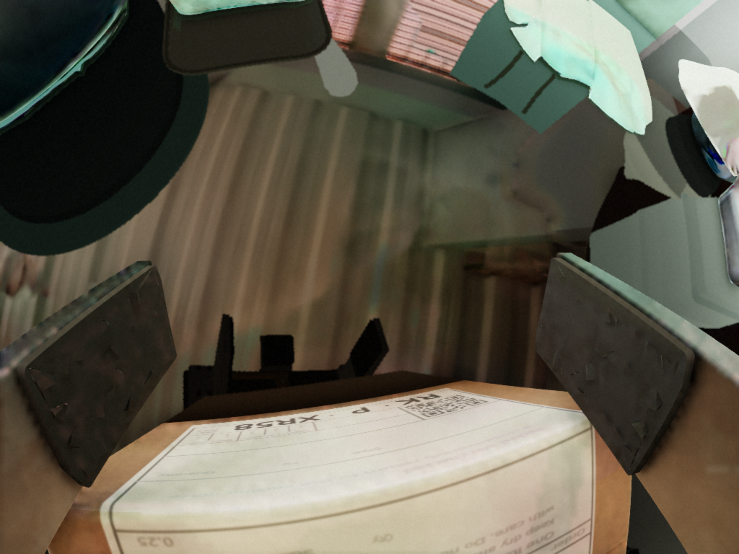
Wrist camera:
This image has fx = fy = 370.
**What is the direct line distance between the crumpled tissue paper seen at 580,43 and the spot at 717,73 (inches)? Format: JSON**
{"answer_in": 6.1}

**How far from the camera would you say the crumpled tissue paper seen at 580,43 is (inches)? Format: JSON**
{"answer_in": 9.1}

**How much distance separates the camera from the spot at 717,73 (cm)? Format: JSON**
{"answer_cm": 19.9}

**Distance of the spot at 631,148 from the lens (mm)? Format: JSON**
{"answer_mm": 224}

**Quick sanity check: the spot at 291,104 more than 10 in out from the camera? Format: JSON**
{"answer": false}

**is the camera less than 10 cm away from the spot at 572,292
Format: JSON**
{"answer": true}

